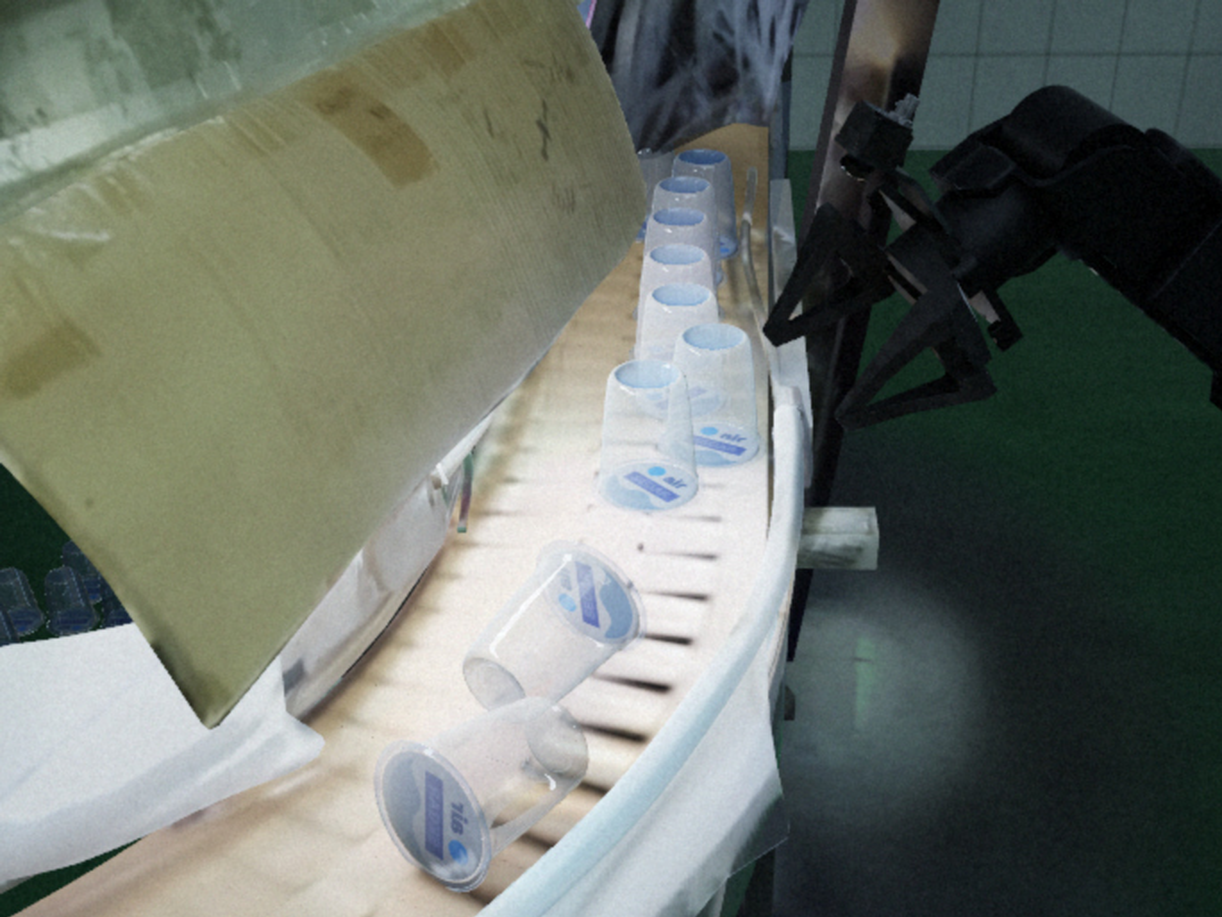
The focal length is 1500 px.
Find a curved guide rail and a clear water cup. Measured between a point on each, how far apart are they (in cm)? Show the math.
Curved guide rail: at (638, 780), depth ≈ 65.9 cm
Clear water cup: at (527, 651), depth ≈ 75.2 cm
Offset across the image ≈ 7.6 cm
Depth offset = 75.2 − 65.9 = 9.3 cm
Distance = √(offset across the image² + depth offset²) = √(7.6² + 9.3²) = 12.0 cm
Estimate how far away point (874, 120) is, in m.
0.716
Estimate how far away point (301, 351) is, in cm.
62.0
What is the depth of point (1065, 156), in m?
0.748
